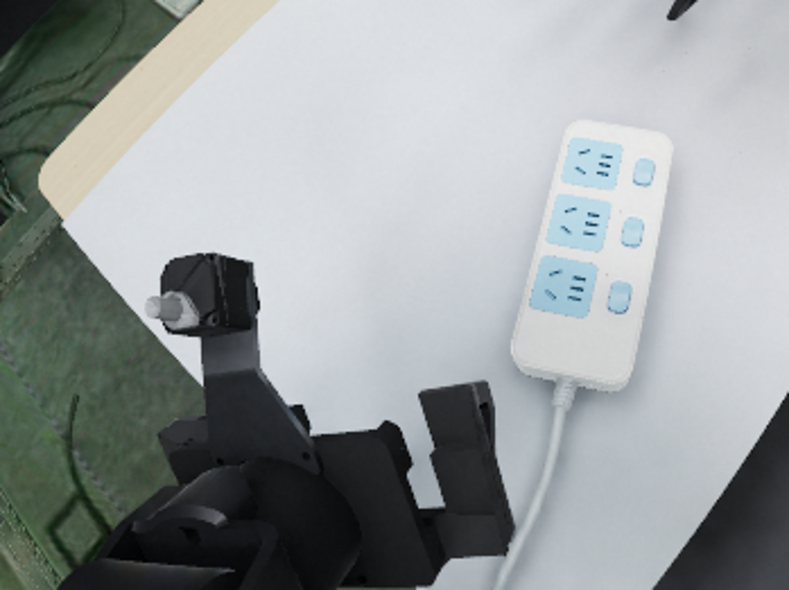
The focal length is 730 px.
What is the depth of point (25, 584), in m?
1.072
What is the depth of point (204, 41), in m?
0.621
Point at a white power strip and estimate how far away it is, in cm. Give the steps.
Pixel: (604, 161)
Endpoints: (533, 254), (650, 277)
Size in the image = sqrt((650 - 533)**2 + (277 - 254)**2) = 119 px
Physical size ~ 7.0 cm
Depth = focal length * physical size / size in the image = 730 * 7.0 / 119 = 42.9 cm
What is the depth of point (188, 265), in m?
0.233
